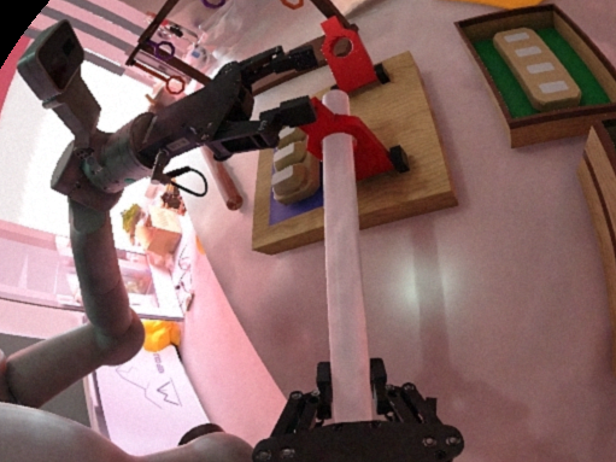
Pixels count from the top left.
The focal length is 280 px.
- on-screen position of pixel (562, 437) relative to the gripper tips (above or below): Below.
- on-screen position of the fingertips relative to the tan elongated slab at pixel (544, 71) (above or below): Below.
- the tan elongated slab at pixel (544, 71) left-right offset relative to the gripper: Right by 8 inches.
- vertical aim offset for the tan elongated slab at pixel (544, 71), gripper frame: Up by 9 inches.
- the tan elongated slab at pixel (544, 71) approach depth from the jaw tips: 3 inches.
